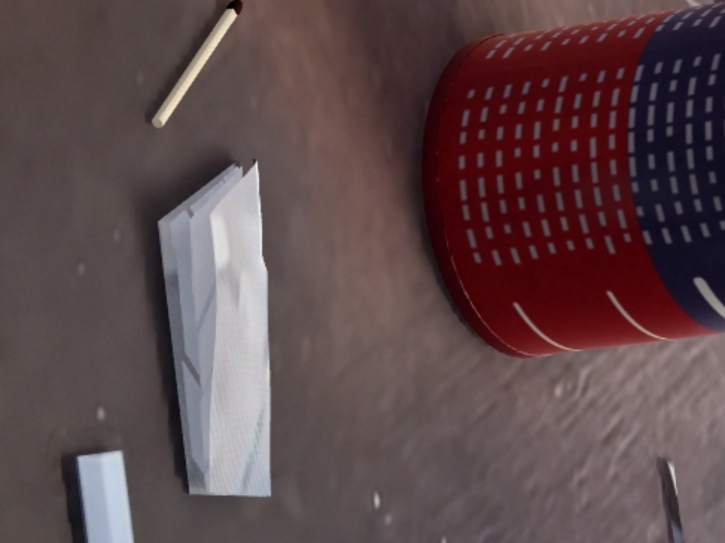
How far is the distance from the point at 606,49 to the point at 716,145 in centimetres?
3.8

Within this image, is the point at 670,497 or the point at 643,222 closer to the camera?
the point at 643,222

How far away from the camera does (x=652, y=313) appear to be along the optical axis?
118.4 centimetres

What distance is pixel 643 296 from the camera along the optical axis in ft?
3.87

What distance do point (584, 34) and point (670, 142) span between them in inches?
1.57

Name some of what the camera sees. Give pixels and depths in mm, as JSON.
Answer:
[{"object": "folded white strip", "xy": [227, 296], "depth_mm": 1116}, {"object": "pale wooden match", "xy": [174, 95], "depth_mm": 1124}, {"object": "loose white strip", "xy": [101, 482], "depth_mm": 1092}]

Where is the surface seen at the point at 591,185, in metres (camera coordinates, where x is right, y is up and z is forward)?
(0.044, 0.017, 1.173)

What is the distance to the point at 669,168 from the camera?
3.819 ft

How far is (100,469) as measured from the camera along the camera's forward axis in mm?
1092

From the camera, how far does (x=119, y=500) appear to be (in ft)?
3.60

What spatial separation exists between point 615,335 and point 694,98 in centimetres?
5.8

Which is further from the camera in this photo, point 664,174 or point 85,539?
point 664,174

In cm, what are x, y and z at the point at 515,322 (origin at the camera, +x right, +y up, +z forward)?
(3.0, -1.0, 119.8)

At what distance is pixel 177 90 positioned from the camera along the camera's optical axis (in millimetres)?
1125

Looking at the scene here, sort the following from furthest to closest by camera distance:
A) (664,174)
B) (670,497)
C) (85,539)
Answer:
(670,497), (664,174), (85,539)

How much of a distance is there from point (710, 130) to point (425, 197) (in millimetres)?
65

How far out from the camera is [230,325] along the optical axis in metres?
1.12

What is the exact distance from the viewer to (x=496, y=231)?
118.7 centimetres
